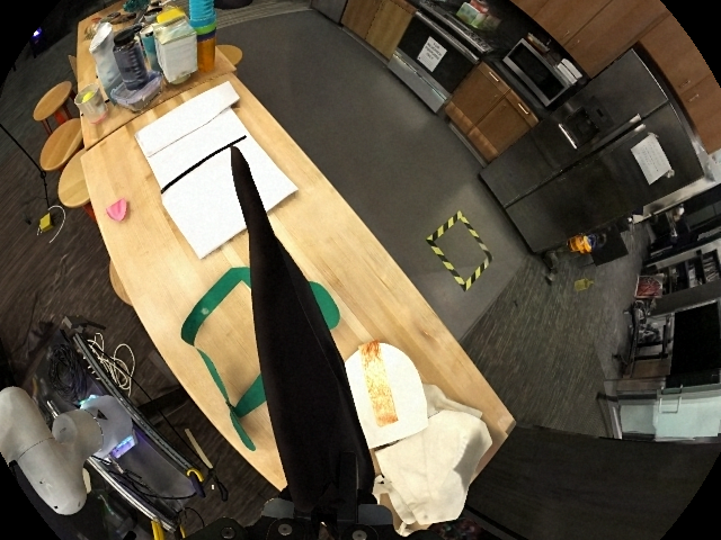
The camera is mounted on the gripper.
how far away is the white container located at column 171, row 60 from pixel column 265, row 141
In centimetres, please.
~43.0 centimetres

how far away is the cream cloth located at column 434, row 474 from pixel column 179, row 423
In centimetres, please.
~146.3 centimetres

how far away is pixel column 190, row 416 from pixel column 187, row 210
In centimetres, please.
~132.9 centimetres

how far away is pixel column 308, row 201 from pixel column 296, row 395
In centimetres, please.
~65.7 centimetres

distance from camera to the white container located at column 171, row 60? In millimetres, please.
~523 millimetres

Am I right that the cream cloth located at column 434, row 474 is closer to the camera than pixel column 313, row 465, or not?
no

